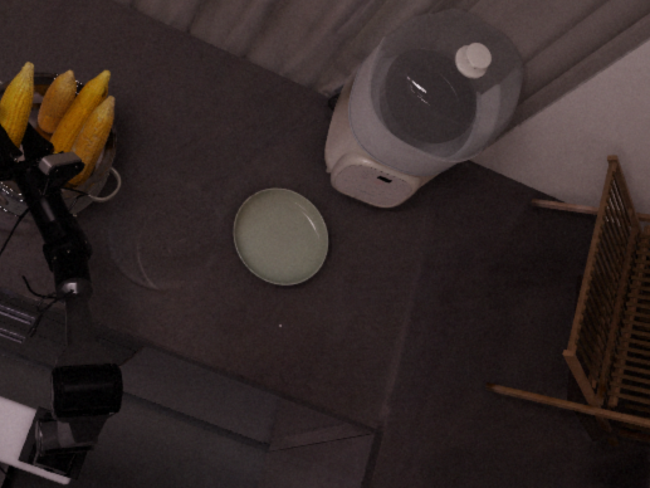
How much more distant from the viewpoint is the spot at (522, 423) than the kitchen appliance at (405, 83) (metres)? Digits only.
0.33
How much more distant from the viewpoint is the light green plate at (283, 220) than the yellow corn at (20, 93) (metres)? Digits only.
0.47
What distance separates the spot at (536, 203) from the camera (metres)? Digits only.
2.07
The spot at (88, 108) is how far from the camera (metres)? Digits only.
1.57
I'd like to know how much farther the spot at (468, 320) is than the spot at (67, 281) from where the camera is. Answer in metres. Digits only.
0.60
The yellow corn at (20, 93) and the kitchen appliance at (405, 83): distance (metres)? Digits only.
0.65
